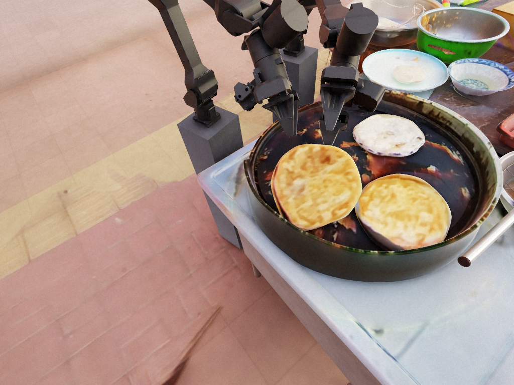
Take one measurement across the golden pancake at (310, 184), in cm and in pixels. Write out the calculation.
Real size ≈ 17.8 cm
Endpoints: (274, 199), (357, 167)
Size in the image = sqrt((357 - 274)^2 + (199 - 167)^2) = 89 px
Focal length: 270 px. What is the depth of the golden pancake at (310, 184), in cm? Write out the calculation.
Depth = focal length * real size / size in the image = 270 * 17.8 / 89 = 54.0 cm
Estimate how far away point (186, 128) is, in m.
0.855
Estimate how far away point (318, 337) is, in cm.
89.0
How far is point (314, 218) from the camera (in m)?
0.559
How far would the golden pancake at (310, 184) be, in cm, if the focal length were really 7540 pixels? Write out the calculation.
Depth = focal length * real size / size in the image = 7540 * 17.8 / 89 = 1508.0 cm
